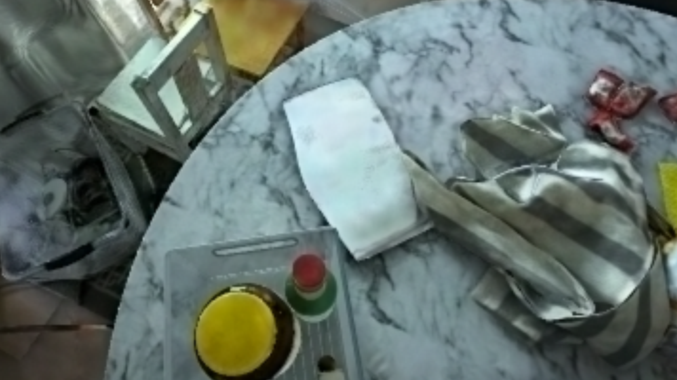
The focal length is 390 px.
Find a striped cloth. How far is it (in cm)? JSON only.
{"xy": [567, 209], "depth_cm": 41.3}
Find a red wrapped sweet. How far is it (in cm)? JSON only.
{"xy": [601, 128], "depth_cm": 49.7}
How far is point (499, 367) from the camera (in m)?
0.41
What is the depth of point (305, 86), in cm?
54.8
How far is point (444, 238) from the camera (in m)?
0.45
